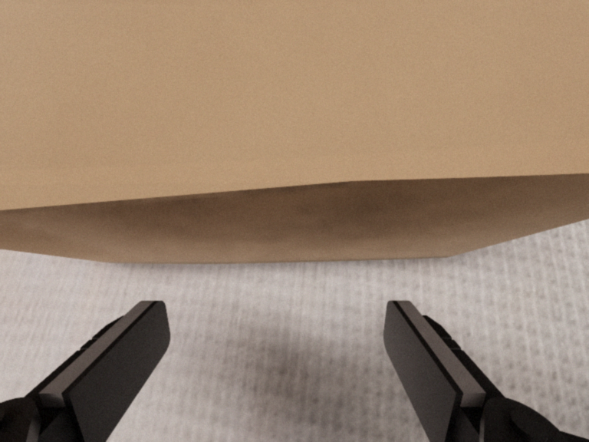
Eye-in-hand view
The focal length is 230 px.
**Range to the spot at (329, 246), in cm? Return JSON.**
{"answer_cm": 11.6}

**camera to the spot at (271, 397) distance pls
In cm, please. Return JSON.**
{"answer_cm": 14.8}

**From where the camera sits, does the spot at (549, 173) lie nearer than the spot at (173, 385)? Return JSON.**
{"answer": true}

**From this vantage point, how far off is the spot at (470, 60), in cm? Return JSON.**
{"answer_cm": 5.6}

**What is the distance between the camera and the spot at (222, 50), in cm? Return JSON.**
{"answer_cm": 6.4}

